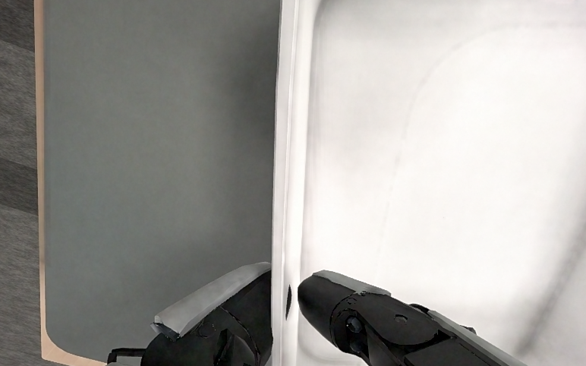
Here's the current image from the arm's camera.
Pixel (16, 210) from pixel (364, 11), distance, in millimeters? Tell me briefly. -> approx 1463 mm
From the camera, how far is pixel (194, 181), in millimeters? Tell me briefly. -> 154 mm from the camera.
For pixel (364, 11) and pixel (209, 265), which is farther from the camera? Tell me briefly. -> Pixel (209, 265) is more distant.
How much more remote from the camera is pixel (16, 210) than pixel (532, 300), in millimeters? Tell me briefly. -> That's about 756 mm.
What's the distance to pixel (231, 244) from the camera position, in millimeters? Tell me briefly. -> It's 167 mm away.
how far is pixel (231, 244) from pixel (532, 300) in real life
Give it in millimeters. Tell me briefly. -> I get 217 mm.
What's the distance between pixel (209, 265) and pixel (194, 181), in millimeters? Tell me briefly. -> I get 62 mm.
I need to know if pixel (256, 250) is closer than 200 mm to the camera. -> Yes.
